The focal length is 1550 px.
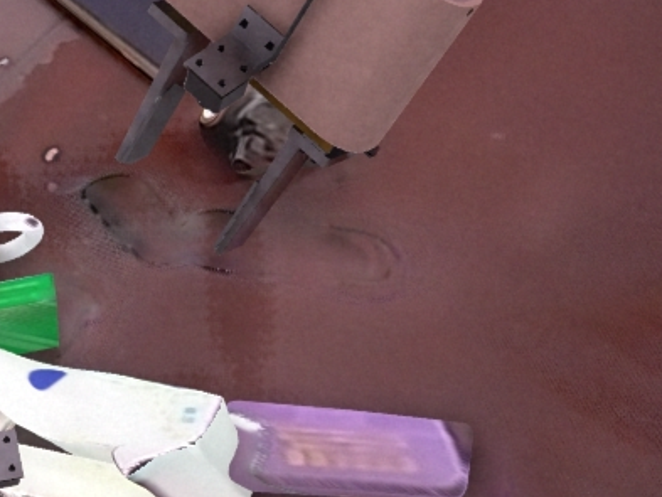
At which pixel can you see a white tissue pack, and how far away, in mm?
[86,405], 982 mm

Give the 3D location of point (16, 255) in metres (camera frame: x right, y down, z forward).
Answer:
(-0.215, 0.004, 1.046)

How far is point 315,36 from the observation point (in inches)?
30.31

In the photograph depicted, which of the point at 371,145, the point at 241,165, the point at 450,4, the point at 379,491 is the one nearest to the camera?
the point at 450,4

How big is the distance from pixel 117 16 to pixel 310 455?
1.244 feet

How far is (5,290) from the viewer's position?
3.225 feet

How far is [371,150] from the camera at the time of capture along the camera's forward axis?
80.7 centimetres

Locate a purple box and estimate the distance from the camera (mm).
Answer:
(401, 469), 1023 mm

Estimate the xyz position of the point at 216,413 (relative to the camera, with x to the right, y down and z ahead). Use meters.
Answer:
(-0.073, 0.106, 0.991)

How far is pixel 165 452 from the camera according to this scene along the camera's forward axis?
36.56 inches

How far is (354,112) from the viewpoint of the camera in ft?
2.535

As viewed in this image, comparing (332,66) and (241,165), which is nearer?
(332,66)

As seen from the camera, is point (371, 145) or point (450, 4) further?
point (371, 145)

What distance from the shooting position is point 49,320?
101.3 cm

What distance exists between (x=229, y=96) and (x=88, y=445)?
0.968 feet

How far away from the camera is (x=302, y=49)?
0.775 metres

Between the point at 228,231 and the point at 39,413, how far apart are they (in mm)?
221

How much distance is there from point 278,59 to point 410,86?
68mm

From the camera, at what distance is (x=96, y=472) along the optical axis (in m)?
0.976
